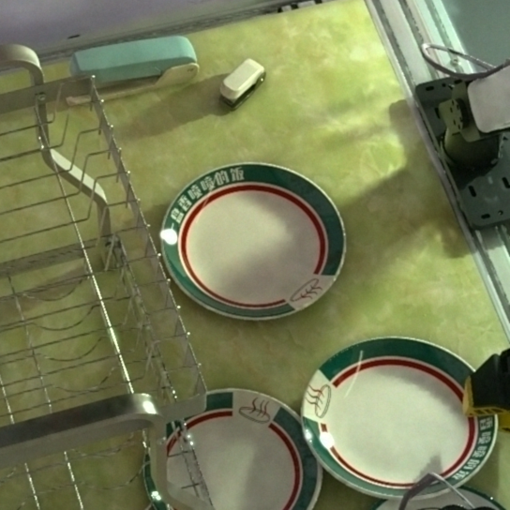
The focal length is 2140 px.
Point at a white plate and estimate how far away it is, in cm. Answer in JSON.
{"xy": [252, 235], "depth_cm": 232.6}
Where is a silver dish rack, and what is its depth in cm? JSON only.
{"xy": [73, 420], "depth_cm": 174.5}
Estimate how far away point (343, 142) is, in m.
2.406
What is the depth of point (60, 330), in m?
2.212
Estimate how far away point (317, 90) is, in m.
2.445
